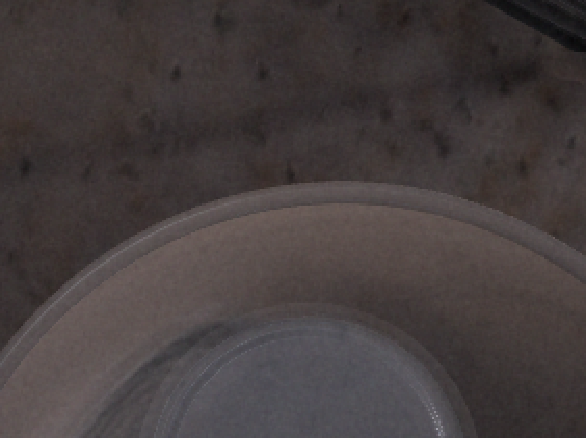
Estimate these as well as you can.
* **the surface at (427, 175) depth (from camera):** 19.5 centimetres
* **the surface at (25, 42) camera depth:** 19.4 centimetres
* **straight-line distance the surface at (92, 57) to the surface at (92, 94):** 0.6 centimetres
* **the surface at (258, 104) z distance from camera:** 19.5 centimetres
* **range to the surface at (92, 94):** 19.4 centimetres
